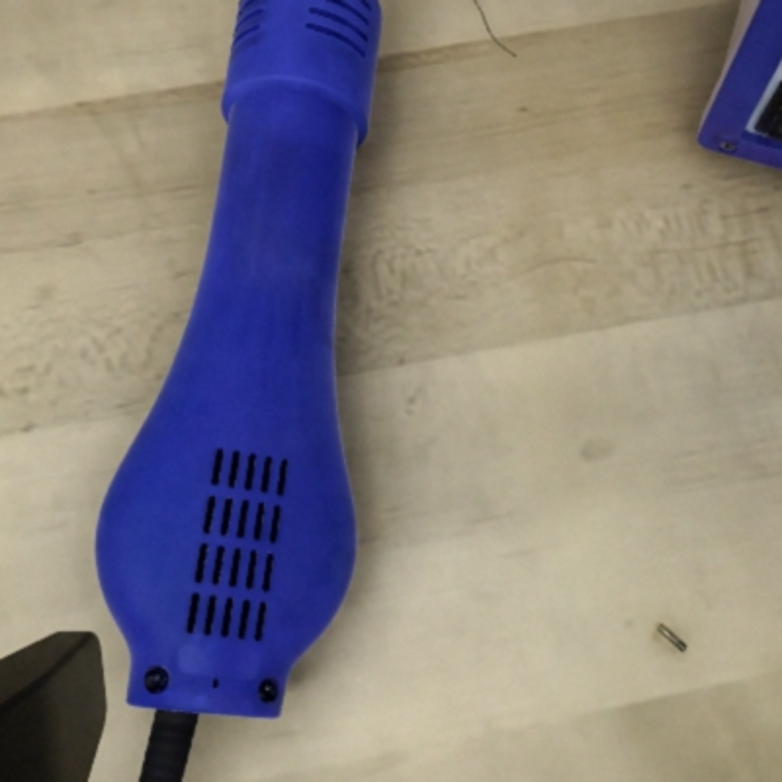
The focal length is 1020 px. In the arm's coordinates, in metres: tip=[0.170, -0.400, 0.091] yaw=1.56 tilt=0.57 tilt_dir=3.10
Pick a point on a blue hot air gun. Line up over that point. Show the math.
Blue hot air gun: pixel (204, 509)
Where the gripper would land: (454, 699)
Error right in the image ≈ -0.052 m
Error up in the image ≈ 0.037 m
Image right, in the arm's axes = (cos(yaw), sin(yaw)) = (cos(1.56), sin(1.56)) = (0.011, 1.000)
Image up, in the arm's axes = (-sin(yaw), cos(yaw)) = (-1.000, 0.011)
Move = error right × image right + error up × image up = -0.052 × (0.011, 1.000) + 0.037 × (-1.000, 0.011) = (-0.038, -0.052) m
New position = tip + move = (0.170, -0.400) + (-0.038, -0.052) = (0.132, -0.452) m
Length of the move = √((-0.038)² + (-0.052)²) = 0.064 m
Lined up before moving (within 0.02 m)? 0.064 ≥ 0.02, so no
